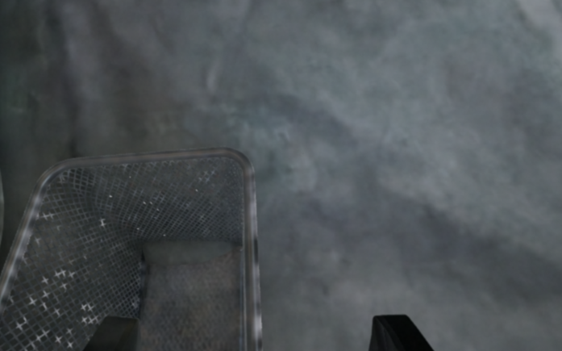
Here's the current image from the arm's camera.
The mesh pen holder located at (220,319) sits 19.4 cm from the camera.
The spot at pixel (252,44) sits 22.2 cm from the camera.
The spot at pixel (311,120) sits 21.6 cm from the camera.
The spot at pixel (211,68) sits 21.8 cm from the camera.
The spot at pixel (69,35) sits 20.9 cm from the camera.
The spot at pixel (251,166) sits 12.9 cm from the camera.
